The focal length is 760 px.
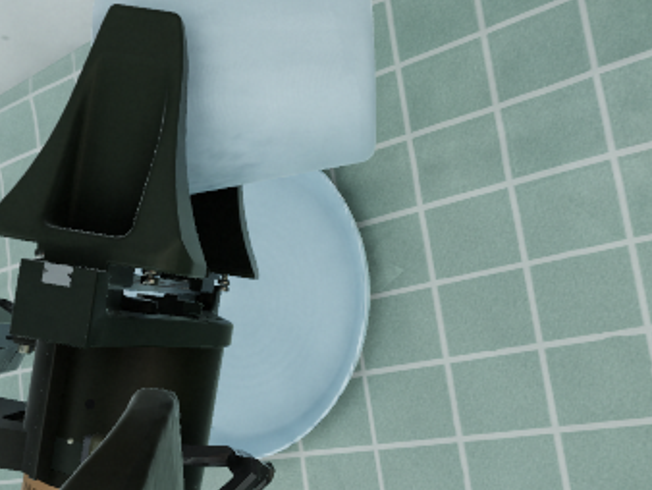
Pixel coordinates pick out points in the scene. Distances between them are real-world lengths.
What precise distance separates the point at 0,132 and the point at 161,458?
1.774 ft

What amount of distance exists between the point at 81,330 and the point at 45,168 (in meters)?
0.048

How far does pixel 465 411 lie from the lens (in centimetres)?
36.8

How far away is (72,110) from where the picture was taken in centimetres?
20.8

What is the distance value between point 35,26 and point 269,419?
0.989ft

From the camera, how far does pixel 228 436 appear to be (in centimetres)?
43.0

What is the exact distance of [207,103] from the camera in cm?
22.5

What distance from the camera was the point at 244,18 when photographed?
22.6 centimetres

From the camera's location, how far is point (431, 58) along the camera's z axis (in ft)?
1.306

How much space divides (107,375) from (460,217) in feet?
0.694

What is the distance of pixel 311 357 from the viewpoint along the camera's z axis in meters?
0.411

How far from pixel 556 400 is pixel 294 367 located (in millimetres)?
141

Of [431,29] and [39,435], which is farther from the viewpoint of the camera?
[431,29]

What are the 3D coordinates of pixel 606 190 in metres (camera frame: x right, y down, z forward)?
(0.125, -0.024, 0.346)

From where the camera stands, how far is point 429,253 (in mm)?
387

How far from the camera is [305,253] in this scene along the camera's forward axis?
0.420 meters

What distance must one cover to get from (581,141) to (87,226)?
0.235 metres

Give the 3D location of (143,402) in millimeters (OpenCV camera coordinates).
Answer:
(-25, 21, 100)

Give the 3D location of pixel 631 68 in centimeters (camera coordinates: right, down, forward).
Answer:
(13.3, -7.6, 34.4)
